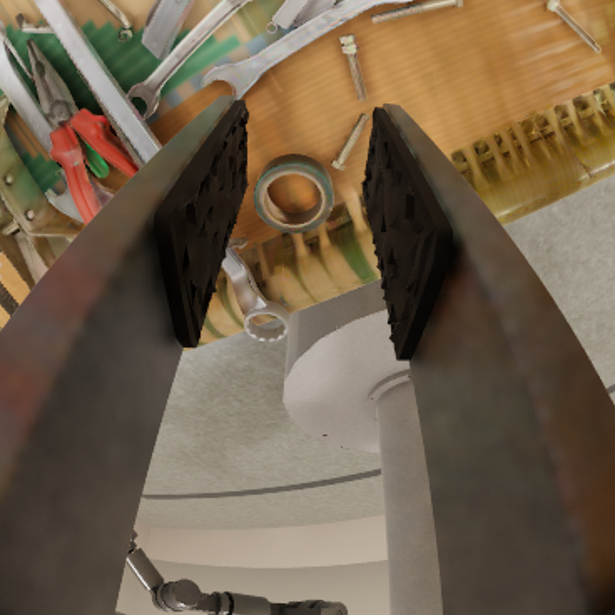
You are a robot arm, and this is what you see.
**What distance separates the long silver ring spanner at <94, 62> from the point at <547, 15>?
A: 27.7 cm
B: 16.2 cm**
A: 27.7 cm

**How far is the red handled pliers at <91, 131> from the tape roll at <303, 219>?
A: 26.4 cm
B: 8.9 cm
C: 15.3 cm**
C: 15.3 cm

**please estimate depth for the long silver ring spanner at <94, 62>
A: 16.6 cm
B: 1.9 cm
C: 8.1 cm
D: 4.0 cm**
A: 16.6 cm

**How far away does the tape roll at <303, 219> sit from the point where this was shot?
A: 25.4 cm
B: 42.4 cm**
A: 25.4 cm

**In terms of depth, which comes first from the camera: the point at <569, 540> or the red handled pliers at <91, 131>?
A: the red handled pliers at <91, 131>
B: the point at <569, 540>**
B: the point at <569, 540>

